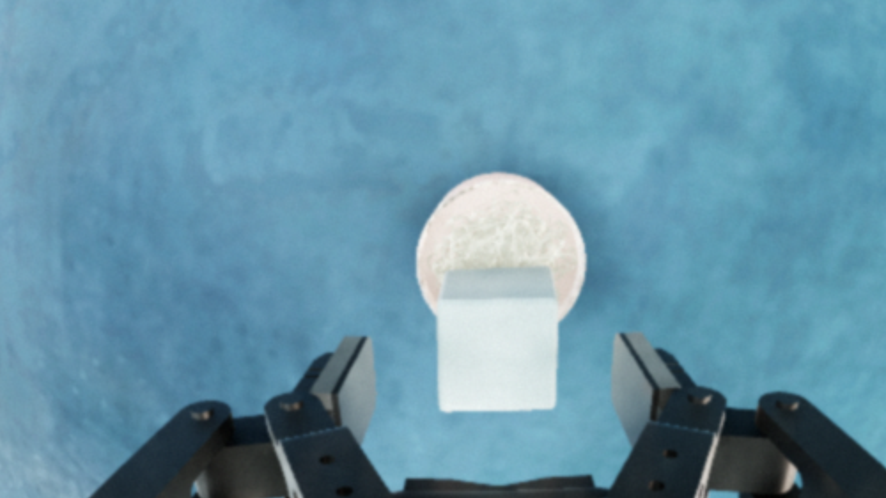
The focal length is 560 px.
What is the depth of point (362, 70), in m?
0.217
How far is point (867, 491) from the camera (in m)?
0.071
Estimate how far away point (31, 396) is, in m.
0.250
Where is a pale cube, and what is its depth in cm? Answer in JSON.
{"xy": [516, 330], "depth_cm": 16.6}
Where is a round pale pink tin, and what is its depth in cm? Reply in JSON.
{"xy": [511, 217], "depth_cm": 19.5}
